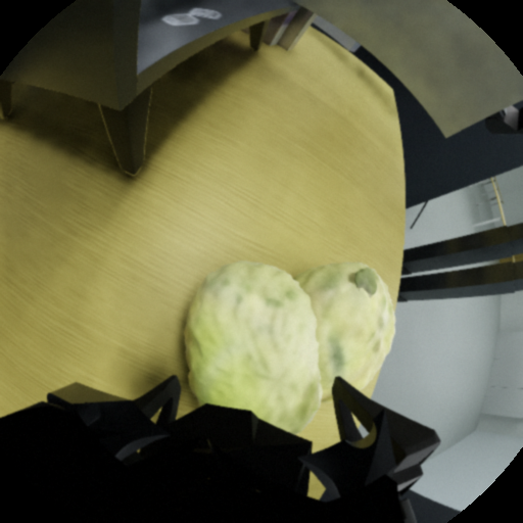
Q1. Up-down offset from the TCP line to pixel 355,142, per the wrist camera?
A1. up: 22.0 cm

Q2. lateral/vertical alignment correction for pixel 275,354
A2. right: 1.2 cm, up: 2.3 cm

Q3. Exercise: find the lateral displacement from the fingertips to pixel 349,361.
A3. right: 7.1 cm

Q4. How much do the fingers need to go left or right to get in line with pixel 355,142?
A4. right: 17.6 cm

